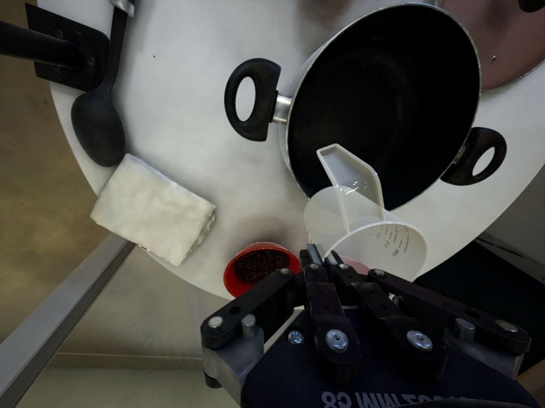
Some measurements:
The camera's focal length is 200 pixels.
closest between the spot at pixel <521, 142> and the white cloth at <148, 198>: the white cloth at <148, 198>
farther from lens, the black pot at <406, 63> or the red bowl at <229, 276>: the red bowl
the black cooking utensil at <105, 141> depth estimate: 276 mm
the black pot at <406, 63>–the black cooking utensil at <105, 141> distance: 446 mm
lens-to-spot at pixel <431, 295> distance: 95 mm
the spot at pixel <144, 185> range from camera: 325 mm
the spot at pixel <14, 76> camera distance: 809 mm
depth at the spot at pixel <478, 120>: 365 mm
